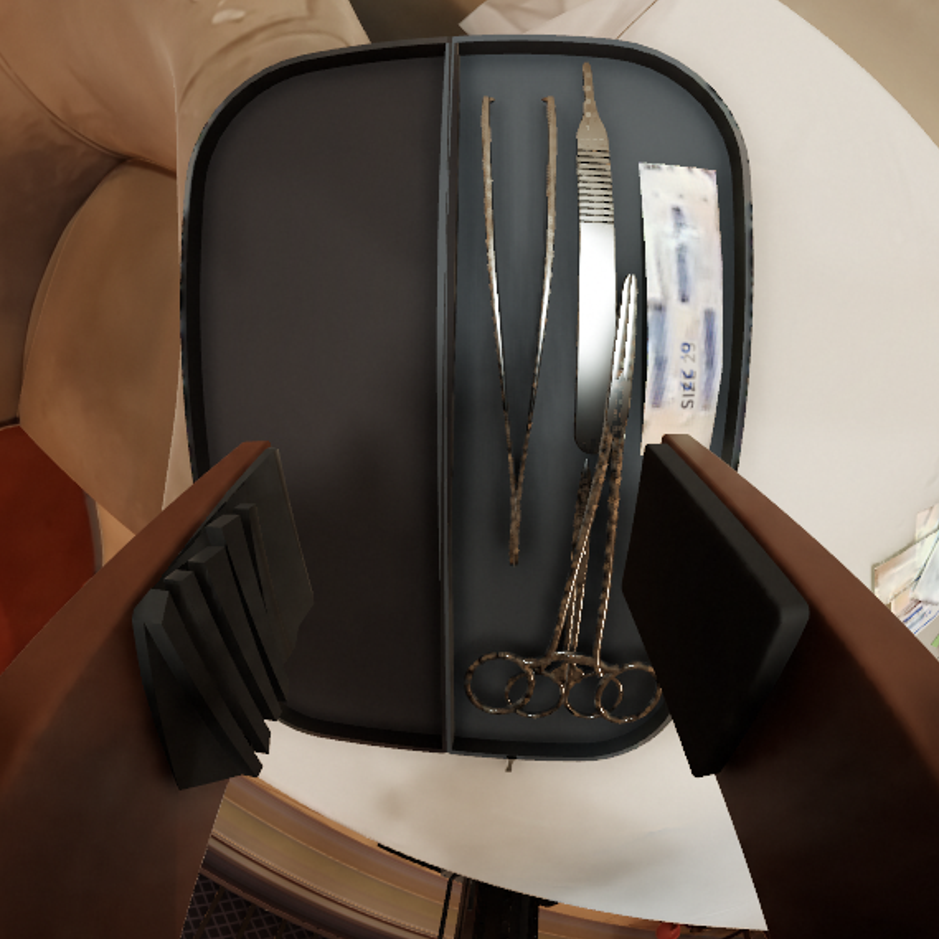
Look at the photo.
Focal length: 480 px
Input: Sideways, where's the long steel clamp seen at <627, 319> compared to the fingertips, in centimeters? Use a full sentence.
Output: Relative to the jaws, the side-to-side position of the long steel clamp seen at <627, 319> is 4.7 centimeters right.
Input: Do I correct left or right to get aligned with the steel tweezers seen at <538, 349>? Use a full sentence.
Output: Compared with the jaws, the steel tweezers seen at <538, 349> is off to the right.
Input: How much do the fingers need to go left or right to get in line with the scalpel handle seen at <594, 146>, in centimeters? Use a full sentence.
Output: The lateral move that lines the hand up with the scalpel handle seen at <594, 146> is 3.9 centimeters right.
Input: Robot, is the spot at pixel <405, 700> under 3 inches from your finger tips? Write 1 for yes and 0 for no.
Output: 0
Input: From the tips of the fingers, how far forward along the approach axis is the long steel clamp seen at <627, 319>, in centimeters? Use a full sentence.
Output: The remaining forward travel before the fingers are even with the long steel clamp seen at <627, 319> is 7.8 centimeters.
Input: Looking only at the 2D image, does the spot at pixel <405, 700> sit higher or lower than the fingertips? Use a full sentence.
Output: The spot at pixel <405, 700> is lower in the 2D image.
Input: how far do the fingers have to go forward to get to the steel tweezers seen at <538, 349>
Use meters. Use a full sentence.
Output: Only counting the approach direction, the steel tweezers seen at <538, 349> is forward of the fingertip plane by 0.075 meters.
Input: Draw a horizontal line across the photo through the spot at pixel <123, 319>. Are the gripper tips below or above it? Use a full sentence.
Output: In the photo, the gripper tips are below the spot at pixel <123, 319>.
